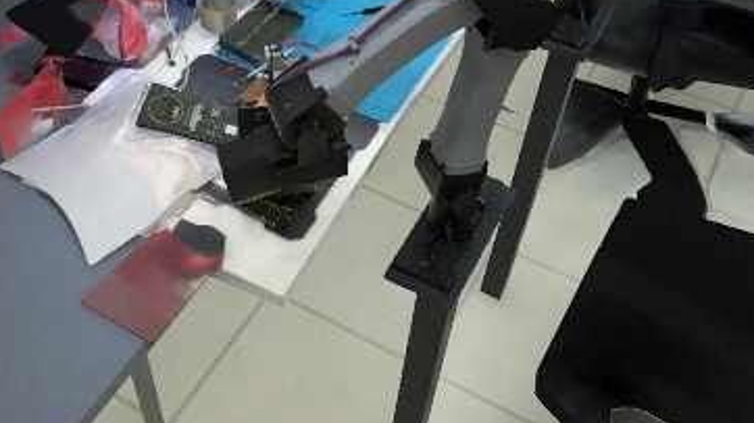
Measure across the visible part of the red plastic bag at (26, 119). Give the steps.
Real size ~ 14.9 cm
Edge pixels: (0, 147), (64, 81)
Apparent size = sqrt((64 - 0)**2 + (147 - 81)**2) = 92 px
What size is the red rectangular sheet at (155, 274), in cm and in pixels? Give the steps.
Real size ~ 17.7 cm
Edge pixels: (116, 322), (198, 225)
Apparent size = sqrt((198 - 116)**2 + (322 - 225)**2) = 127 px
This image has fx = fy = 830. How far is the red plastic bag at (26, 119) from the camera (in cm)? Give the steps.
Distance = focal length * real size / apparent size = 830 * 14.9 / 92 = 134.4 cm
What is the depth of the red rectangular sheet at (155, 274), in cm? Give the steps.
Distance = focal length * real size / apparent size = 830 * 17.7 / 127 = 115.7 cm
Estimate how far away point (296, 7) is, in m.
1.494
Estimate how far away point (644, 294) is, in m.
1.458
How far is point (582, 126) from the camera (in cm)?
236.0
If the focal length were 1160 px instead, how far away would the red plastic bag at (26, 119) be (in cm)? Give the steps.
Distance = focal length * real size / apparent size = 1160 * 14.9 / 92 = 187.9 cm
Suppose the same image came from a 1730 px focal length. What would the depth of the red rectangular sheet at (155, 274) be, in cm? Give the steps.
Distance = focal length * real size / apparent size = 1730 * 17.7 / 127 = 241.1 cm
